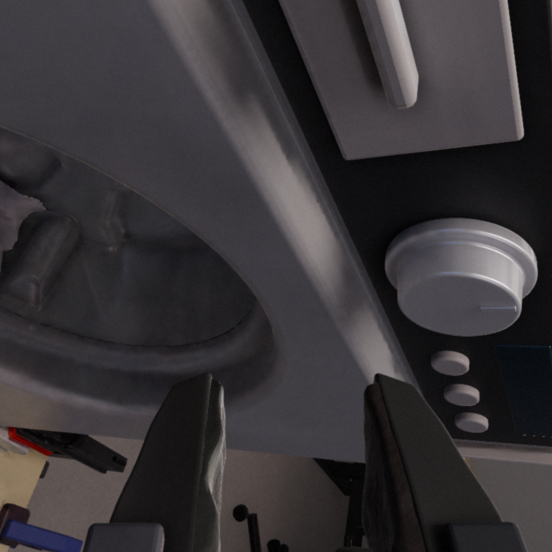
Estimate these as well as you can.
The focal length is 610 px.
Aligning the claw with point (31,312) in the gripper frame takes 0.16 meters left and 0.17 meters down.
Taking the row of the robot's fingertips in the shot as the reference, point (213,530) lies below it.
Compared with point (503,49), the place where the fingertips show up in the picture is lower.
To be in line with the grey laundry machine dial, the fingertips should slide 0.06 meters right.
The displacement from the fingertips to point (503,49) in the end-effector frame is 0.05 meters right, 0.06 meters up and 0.05 meters forward.
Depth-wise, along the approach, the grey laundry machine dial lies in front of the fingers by 0.06 meters.
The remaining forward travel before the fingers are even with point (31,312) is 0.23 meters.
